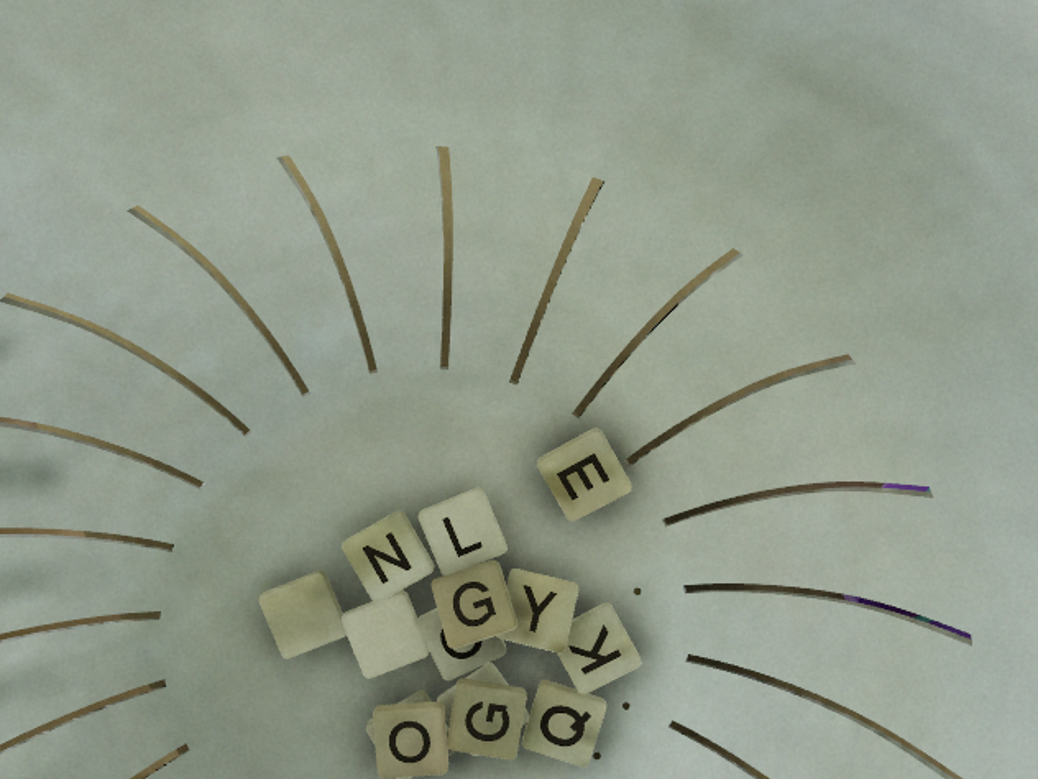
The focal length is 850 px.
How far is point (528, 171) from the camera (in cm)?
15.2
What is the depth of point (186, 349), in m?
0.200
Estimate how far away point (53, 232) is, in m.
0.141
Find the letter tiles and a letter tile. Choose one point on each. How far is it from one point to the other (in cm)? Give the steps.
Letter tiles: at (597, 475), depth ≈ 21.8 cm
Letter tile: at (413, 733), depth ≈ 22.3 cm
Offset across the image ≈ 8.3 cm
Depth offset = 22.3 - 21.8 = 0.5 cm
Distance = √(offset across the image² + depth offset²) = √(8.3² + 0.5²) = 8.3 cm
